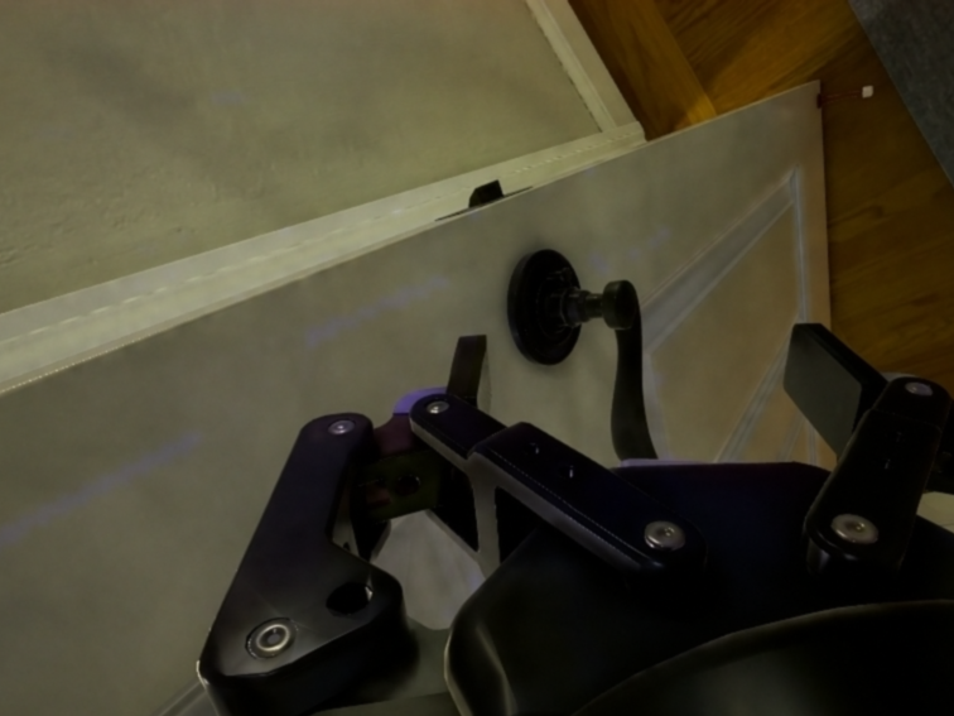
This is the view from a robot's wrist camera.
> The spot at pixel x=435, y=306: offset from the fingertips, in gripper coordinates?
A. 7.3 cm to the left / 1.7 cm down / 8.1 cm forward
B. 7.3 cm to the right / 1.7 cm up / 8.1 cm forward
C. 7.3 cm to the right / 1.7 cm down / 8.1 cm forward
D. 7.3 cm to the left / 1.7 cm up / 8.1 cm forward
A.
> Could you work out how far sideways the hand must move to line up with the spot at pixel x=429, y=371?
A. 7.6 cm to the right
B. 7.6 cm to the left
B.
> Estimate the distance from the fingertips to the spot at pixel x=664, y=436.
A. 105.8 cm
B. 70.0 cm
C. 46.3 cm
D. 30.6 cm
D.
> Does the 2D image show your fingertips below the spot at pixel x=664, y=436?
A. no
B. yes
A.
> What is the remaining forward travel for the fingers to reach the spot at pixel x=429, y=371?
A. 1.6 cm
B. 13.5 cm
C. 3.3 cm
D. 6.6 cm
D.
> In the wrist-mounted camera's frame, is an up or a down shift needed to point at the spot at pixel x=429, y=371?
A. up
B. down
B.
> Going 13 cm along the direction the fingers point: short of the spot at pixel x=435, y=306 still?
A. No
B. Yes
A.
